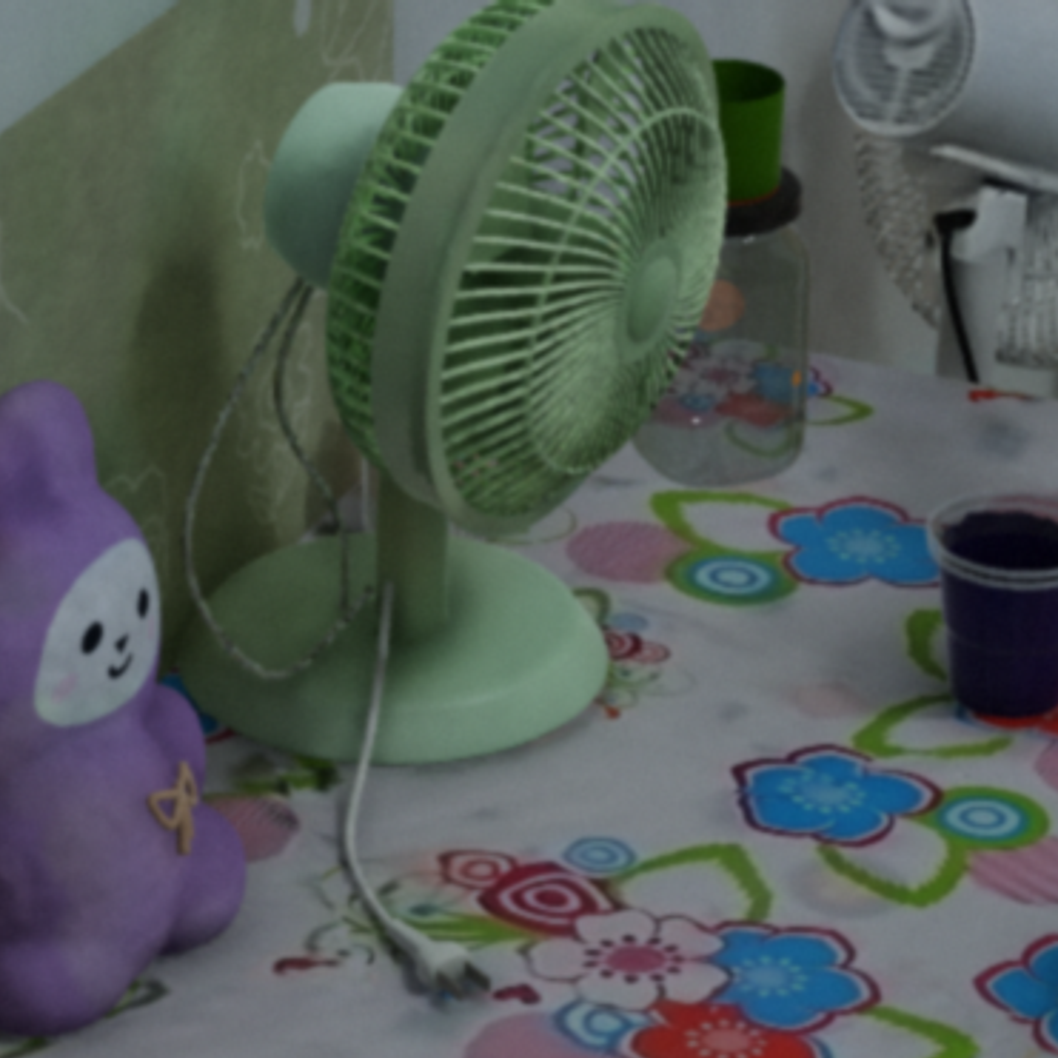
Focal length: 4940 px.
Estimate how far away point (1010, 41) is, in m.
2.615
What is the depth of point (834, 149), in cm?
298.7
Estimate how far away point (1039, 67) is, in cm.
263.1
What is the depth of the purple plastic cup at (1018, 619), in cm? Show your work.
Actual size: about 10.0 cm
Edges: (1018, 490), (1018, 717)
Size in pixels = 717 - 490 = 227 px
Depth = focal length * actual size / size in pixels = 4940 * 10.0 / 227 = 217.6 cm
